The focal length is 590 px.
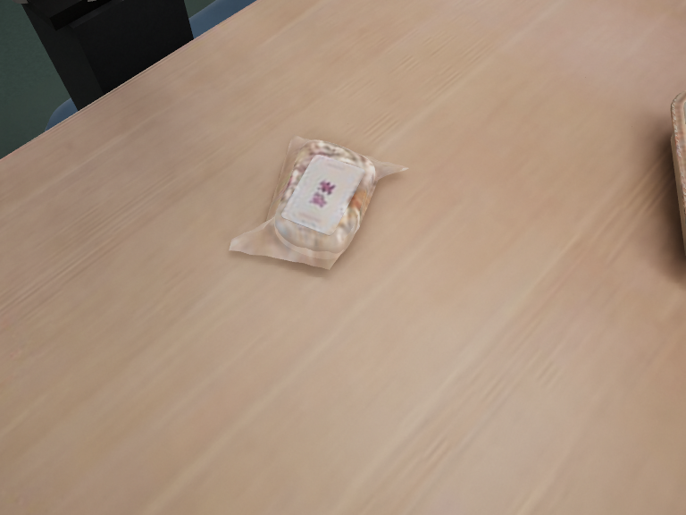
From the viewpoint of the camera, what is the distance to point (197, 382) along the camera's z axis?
0.431 m

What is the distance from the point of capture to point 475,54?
2.006 ft

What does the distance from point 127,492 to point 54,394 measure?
0.093 meters

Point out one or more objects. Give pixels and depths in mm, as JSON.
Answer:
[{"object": "lidded food box", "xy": [676, 165], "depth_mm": 524}]

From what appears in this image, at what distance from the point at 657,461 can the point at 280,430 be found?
0.863 feet

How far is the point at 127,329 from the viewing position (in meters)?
0.452

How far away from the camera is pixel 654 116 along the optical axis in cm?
56.8

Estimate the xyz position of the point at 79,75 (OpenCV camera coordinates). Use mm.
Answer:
(-332, -229, 737)

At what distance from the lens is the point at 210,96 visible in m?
0.578

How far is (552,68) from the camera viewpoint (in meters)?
0.601

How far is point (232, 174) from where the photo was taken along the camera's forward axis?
0.529 meters

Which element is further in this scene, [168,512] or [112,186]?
[112,186]

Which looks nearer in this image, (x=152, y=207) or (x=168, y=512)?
(x=168, y=512)

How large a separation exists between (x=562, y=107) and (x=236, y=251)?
346 millimetres

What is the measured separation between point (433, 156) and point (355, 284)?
5.99 inches

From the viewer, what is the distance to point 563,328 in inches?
17.91

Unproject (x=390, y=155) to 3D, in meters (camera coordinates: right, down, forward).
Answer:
(0.044, -0.095, 0.542)
